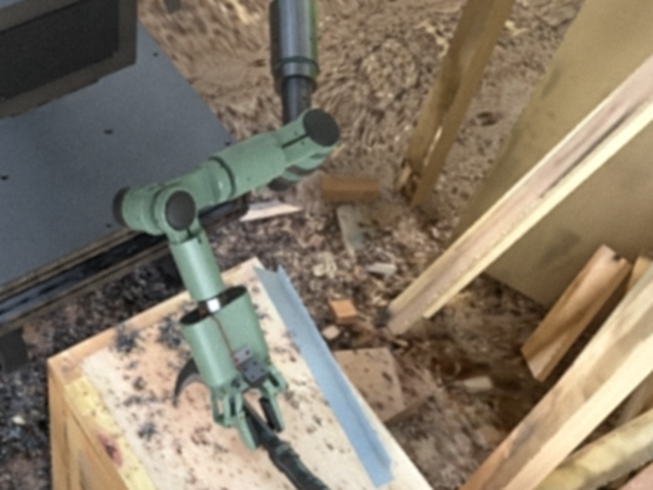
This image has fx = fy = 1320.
Tell me the distance between the camera and the short brown plank at <578, 317>. [feet] Format: JSON
Answer: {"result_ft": 7.8}
please estimate depth for the blue-grey angle strip at <313, 354>
[feet] Format: JSON
Answer: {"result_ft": 6.2}
Estimate the distance between the camera and the wooden beam at <425, 150>. [feet] Format: JSON
Answer: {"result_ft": 8.2}
I need the depth offset of the spot at <505, 11> relative to the spot at <91, 12>, please. [feet] Format: JSON
Answer: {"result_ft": 1.3}
Tell me the distance from the viewpoint to the spot at <153, 374>. [feet] Format: JSON
Answer: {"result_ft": 6.1}
How far off is the spot at <195, 370> from whoever took this picture? [feet] Format: JSON
Answer: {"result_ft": 5.8}
Compute the norm of the vector from the wooden beam at <425, 150> to the short brown plank at <578, 317>. [feet] Format: JSON
Answer: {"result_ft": 1.4}
